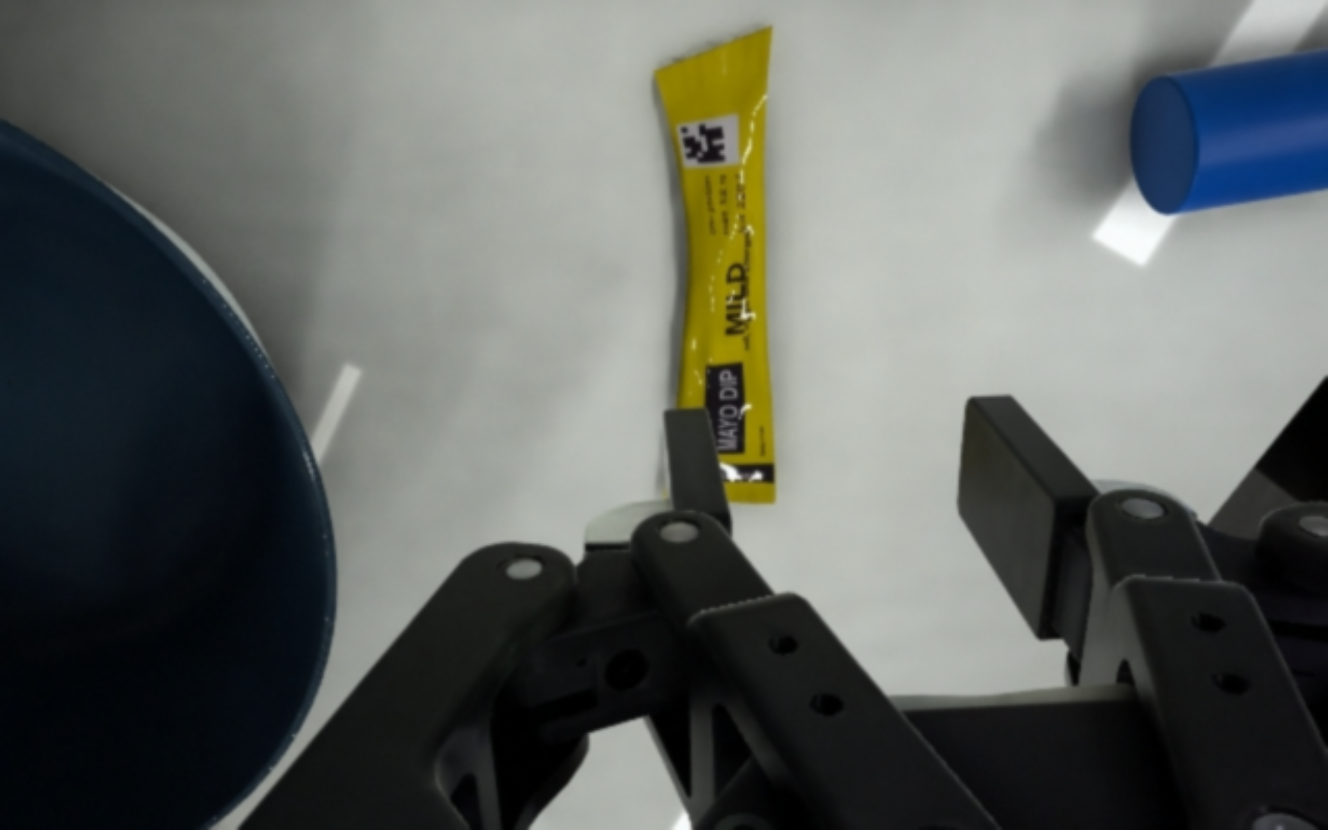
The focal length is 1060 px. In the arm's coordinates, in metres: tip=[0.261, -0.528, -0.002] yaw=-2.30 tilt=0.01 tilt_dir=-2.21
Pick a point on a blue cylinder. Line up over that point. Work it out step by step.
Blue cylinder: at (1266, 146)
Where the gripper would land: (762, 308)
Error right in the image ≈ 0.098 m
Error up in the image ≈ 0.037 m
Image right, in the arm's axes = (cos(yaw), sin(yaw)) = (cos(-2.30), sin(-2.30)) = (-0.666, -0.746)
Image up, in the arm's axes = (-sin(yaw), cos(yaw)) = (0.746, -0.666)
Move = error right · image right + error up · image up = 0.098 · (-0.666, -0.746) + 0.037 · (0.746, -0.666) = (-0.038, -0.098) m
Goal = tip + move = (0.261, -0.528) + (-0.038, -0.098) = (0.223, -0.626) m
Distance to move = √((-0.038)² + (-0.098)²) = 0.105 m
Lined up before moving (within 0.02 m)? 0.105 ≥ 0.02, so no
